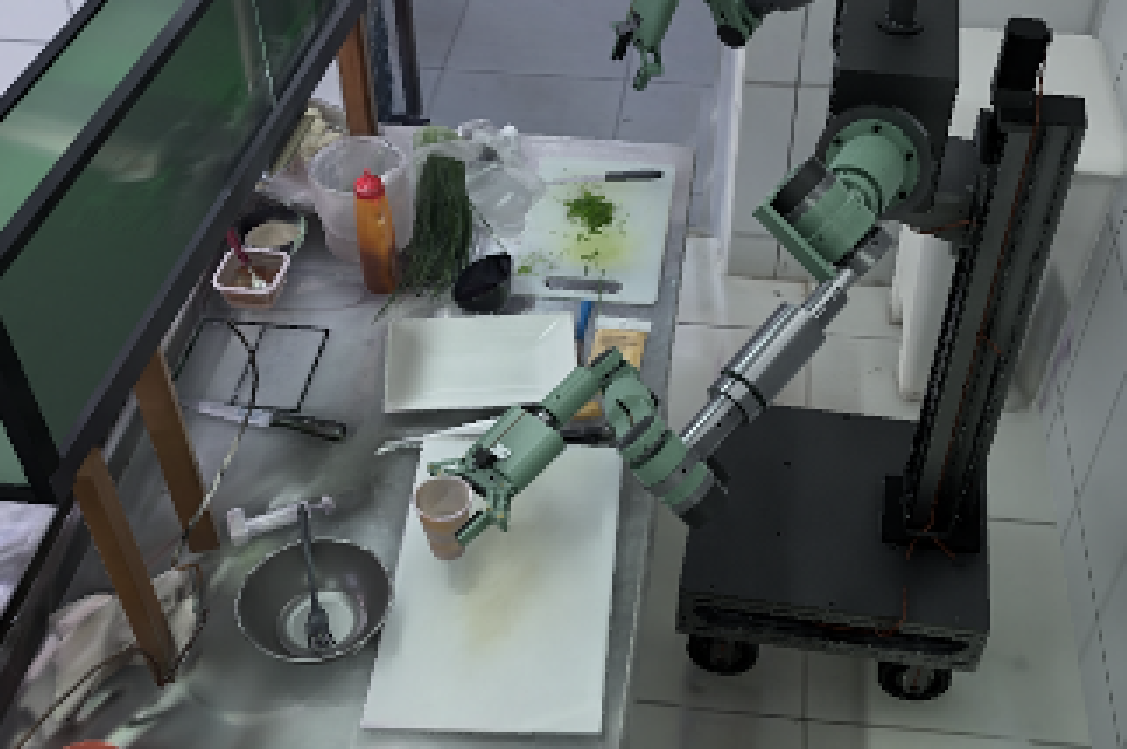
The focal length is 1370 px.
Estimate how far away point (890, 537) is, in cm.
263.2
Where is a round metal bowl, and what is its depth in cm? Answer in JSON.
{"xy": [278, 621], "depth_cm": 183.3}
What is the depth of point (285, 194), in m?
2.447
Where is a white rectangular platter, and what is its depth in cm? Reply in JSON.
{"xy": [505, 351], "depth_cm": 219.1}
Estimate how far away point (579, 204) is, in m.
2.439
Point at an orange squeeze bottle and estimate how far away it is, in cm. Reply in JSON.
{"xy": [372, 260], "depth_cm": 223.8}
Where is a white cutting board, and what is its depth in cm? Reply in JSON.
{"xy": [568, 253], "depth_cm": 236.2}
